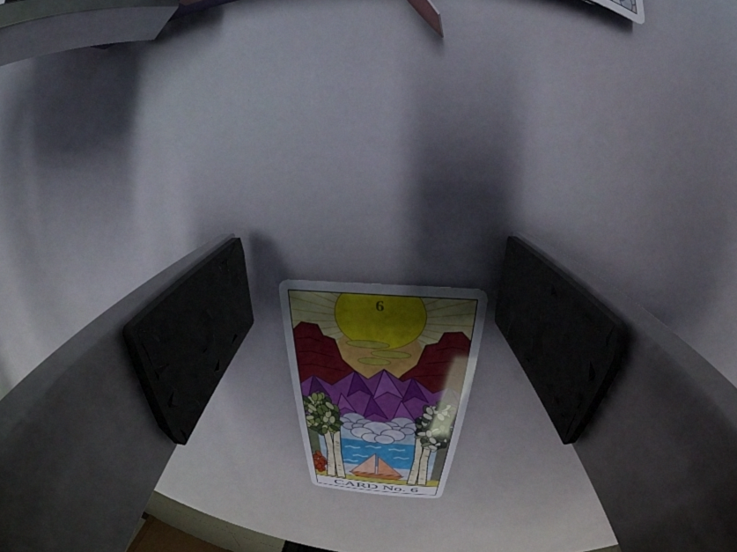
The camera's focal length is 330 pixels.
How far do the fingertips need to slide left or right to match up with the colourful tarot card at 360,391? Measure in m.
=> Left by 0.004 meters.
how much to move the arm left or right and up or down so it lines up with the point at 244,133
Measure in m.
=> Left by 0.035 meters, up by 0.037 meters.
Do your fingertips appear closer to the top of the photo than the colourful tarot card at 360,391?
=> Yes.
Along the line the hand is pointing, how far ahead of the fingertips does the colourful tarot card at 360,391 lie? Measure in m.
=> About 0.007 meters.
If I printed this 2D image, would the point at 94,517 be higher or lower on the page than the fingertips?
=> Lower.
